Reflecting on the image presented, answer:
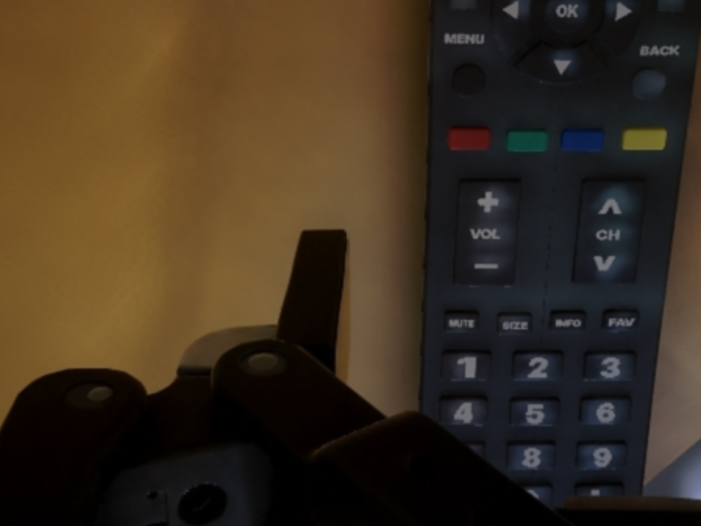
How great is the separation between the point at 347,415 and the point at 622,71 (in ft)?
0.315

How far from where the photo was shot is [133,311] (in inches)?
8.89

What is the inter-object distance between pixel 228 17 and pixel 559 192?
73 mm

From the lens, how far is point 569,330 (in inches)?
7.60

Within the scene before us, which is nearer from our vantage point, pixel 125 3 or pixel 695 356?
pixel 125 3

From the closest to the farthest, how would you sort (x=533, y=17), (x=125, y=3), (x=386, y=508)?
(x=386, y=508) < (x=533, y=17) < (x=125, y=3)

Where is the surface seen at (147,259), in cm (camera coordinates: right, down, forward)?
(-4.4, -0.1, 22.0)

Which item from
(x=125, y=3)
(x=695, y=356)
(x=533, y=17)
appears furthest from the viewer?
(x=695, y=356)

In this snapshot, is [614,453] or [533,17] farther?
[614,453]

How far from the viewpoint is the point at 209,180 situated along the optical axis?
0.692 feet

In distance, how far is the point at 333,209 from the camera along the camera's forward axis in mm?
213

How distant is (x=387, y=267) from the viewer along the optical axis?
0.218 metres

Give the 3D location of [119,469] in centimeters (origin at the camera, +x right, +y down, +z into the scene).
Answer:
(-2.4, 2.1, 10.5)

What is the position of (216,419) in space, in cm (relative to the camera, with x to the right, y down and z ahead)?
(-1.5, 1.8, 11.4)

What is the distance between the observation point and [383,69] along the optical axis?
0.198m

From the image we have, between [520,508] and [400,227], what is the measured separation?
0.132 m

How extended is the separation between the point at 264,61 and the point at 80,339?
0.078 metres

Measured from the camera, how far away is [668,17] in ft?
0.550

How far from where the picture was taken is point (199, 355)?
12.7cm

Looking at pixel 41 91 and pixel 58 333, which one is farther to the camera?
pixel 58 333

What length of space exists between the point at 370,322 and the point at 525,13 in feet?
0.276

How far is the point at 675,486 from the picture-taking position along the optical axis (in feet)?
2.279

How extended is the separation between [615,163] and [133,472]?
0.108m
